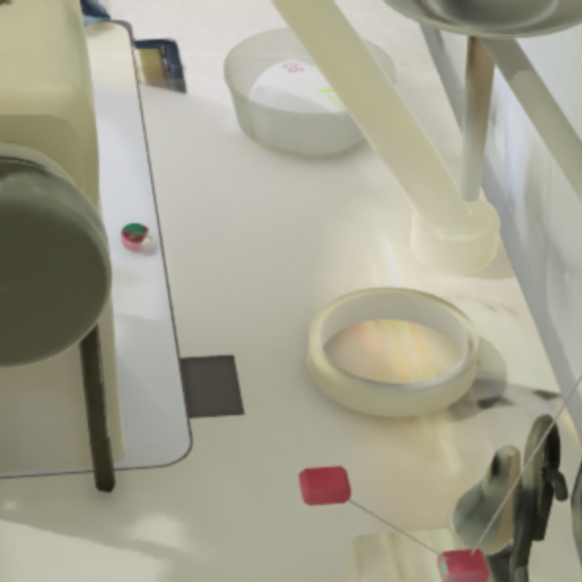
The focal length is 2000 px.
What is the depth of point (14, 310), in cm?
88.3
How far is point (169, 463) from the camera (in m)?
1.034
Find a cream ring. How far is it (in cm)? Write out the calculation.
Location: (362, 401)
Edge pixels: (308, 351), (478, 351)
Apparent span = 478 − 308 = 170 px
Actual span ≈ 9.2 cm
Depth = focal length × actual span / apparent span = 2000 × 9.2 / 170 = 108.2 cm
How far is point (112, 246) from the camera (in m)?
1.183
